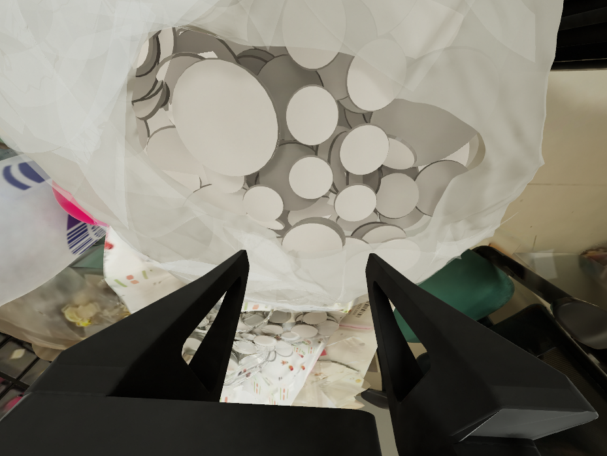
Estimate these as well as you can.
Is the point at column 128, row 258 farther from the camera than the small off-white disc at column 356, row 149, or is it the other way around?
the point at column 128, row 258
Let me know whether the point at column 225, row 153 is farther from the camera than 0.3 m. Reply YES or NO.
NO
